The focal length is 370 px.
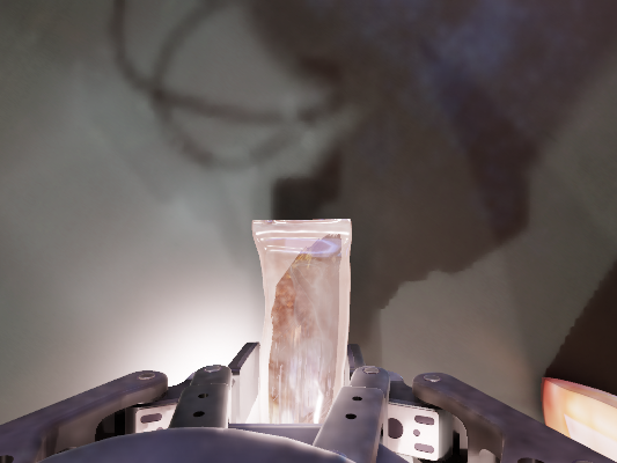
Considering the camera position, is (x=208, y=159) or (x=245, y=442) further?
(x=208, y=159)

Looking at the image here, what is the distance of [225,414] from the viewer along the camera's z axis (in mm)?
82

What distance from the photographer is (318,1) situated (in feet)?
0.707

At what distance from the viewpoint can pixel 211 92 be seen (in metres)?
0.218

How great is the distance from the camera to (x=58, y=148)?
0.223m

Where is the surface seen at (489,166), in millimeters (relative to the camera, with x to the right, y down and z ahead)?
(107, -39, 210)

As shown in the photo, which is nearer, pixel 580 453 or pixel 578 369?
pixel 580 453

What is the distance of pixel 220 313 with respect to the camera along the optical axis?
0.218m

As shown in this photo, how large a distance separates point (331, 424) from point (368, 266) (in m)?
0.142

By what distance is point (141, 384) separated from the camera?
109 millimetres

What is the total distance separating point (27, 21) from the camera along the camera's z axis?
224 mm

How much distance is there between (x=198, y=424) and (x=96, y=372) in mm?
181

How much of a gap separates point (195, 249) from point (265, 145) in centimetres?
7.4

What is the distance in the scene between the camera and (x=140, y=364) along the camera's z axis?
220 mm

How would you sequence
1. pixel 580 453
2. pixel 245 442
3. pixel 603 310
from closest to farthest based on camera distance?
pixel 245 442, pixel 580 453, pixel 603 310

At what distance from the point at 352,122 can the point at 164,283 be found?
0.145 meters

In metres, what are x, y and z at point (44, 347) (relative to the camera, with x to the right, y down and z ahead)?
(-0.153, 0.068, 0.223)
